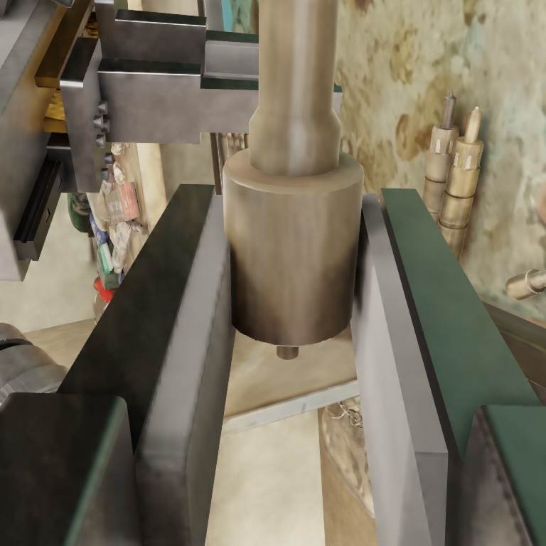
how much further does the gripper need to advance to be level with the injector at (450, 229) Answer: 28.9 cm
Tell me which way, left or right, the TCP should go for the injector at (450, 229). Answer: right
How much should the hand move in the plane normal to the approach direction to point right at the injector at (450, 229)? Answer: right by 9.5 cm, then down by 13.4 cm
